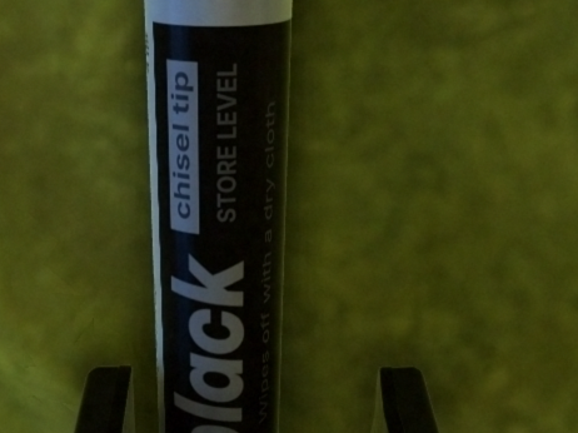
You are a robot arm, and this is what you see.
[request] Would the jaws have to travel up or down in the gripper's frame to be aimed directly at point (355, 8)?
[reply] Up
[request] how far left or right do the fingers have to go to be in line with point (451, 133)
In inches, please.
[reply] 1.1 in to the right
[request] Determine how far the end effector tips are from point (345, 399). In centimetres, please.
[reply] About 1.8 cm
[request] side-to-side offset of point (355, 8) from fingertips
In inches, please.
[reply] 0.6 in to the right
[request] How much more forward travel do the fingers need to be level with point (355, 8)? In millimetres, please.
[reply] About 20 mm
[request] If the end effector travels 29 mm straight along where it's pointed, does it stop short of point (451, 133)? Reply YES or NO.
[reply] NO
